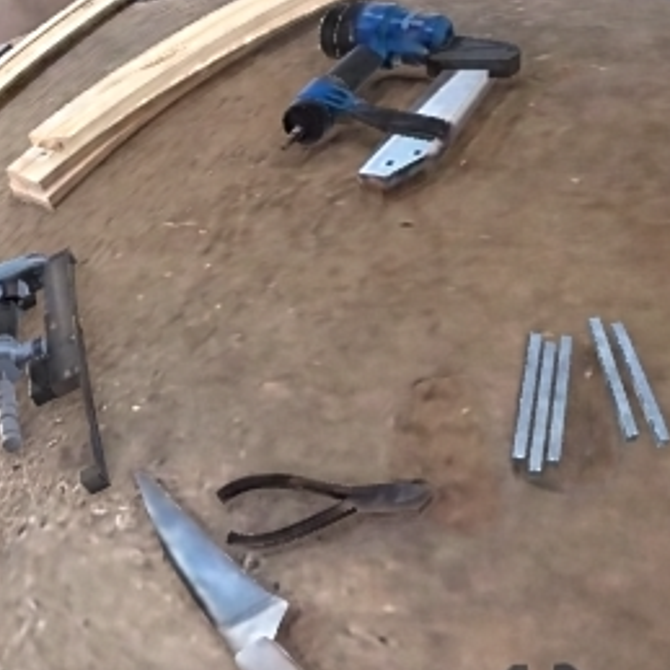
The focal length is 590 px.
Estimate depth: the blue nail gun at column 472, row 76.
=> 69.5 centimetres
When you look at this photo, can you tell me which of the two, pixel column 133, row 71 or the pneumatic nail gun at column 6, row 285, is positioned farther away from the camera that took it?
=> Pixel column 133, row 71
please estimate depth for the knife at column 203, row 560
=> 39.1 centimetres
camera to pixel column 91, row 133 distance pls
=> 78.5 centimetres
